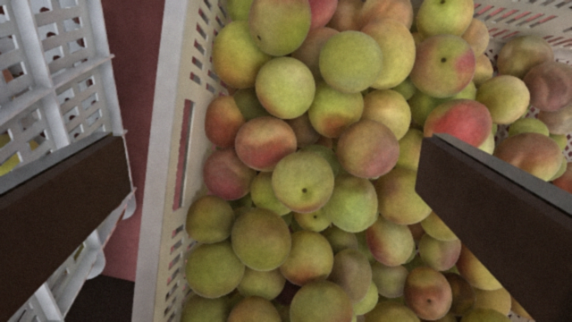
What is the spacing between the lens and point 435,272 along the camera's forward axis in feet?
1.147

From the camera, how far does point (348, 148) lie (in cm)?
29.5

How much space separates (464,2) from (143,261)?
356mm

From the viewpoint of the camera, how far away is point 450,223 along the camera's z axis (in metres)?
0.070

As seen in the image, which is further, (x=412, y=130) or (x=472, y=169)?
(x=412, y=130)

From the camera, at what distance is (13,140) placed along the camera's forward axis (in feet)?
0.702

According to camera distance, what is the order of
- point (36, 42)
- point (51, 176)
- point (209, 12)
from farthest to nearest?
point (209, 12) → point (36, 42) → point (51, 176)

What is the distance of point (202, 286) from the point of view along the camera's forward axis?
30.1 cm

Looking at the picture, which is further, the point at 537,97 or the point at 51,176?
the point at 537,97

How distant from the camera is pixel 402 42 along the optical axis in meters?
0.296

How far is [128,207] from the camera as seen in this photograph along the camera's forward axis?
16.32 inches

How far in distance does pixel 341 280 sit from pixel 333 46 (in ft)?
0.703

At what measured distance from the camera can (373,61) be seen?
0.890 ft

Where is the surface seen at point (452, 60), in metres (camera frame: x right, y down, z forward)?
(0.148, -0.089, 0.297)

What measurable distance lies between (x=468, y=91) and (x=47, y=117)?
1.351 ft

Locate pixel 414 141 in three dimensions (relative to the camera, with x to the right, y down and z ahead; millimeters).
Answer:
(130, -19, 339)

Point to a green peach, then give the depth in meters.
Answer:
[340,67], 0.274 meters

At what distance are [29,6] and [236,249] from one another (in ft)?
0.747
